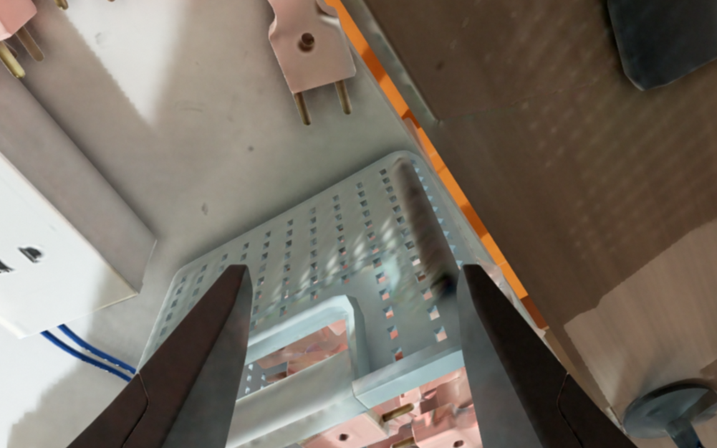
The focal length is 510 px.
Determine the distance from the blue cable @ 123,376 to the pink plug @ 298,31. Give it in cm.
24.2

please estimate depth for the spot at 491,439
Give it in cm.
10.1

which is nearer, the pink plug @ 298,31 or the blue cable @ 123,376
pink plug

